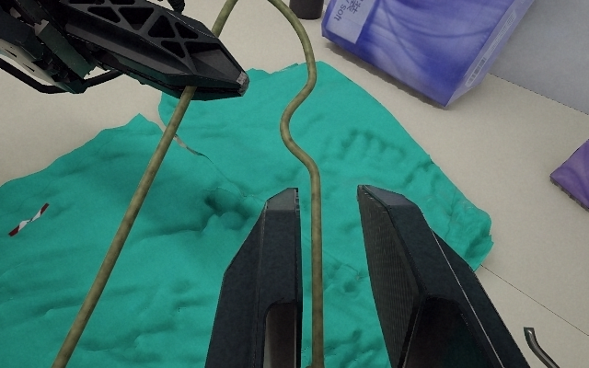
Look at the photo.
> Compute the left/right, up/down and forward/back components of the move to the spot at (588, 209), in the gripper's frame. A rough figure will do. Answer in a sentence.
It's 31 cm to the right, 14 cm down and 20 cm forward.
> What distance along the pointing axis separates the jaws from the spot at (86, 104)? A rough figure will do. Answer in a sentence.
In the pointing direction, the distance still to close between the jaws and the spot at (86, 104) is 29 cm.
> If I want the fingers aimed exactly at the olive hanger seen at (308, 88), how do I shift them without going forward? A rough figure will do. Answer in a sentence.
The lateral and vertical move bringing the gripper in line with the olive hanger seen at (308, 88) is 0 cm to the left and 2 cm up.
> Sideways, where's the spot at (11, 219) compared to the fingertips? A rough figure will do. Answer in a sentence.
The side-to-side move that centers the gripper on the spot at (11, 219) is 24 cm to the left.
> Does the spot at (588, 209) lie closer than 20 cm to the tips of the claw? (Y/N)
N.
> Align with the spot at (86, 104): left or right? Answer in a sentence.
From the hand's current position, the spot at (86, 104) is to the left.
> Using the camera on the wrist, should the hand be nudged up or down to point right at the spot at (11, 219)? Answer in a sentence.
The gripper, to aim squarely at the spot at (11, 219), must move in the image down.
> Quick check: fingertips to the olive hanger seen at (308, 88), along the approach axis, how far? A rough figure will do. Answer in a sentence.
The axial distance from the jaws to the olive hanger seen at (308, 88) is 5 cm.
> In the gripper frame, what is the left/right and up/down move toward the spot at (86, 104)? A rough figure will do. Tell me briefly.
Move 25 cm to the left and 5 cm down.
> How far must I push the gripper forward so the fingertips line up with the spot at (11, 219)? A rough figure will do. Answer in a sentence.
The axial distance from the jaws to the spot at (11, 219) is 13 cm.
